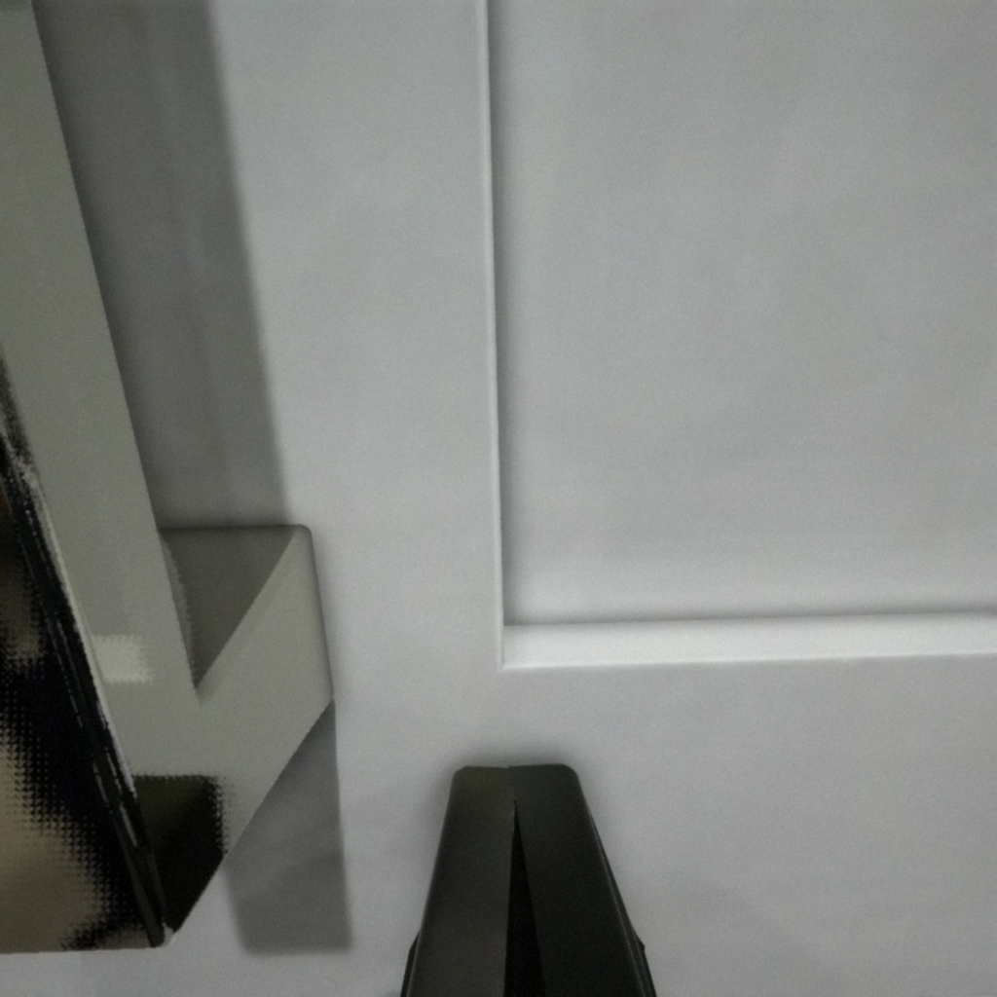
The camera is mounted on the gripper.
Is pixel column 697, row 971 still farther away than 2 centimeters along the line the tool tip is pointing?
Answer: No.
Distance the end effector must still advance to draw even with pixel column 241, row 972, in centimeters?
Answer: 0.6
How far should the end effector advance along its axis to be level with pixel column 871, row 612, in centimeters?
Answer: 0.7
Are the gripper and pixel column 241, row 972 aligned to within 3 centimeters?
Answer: No.
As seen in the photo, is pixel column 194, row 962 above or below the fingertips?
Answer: Below.
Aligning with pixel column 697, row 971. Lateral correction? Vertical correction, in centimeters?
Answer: 2.5 to the right and 2.5 down
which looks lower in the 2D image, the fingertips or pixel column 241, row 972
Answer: Pixel column 241, row 972.
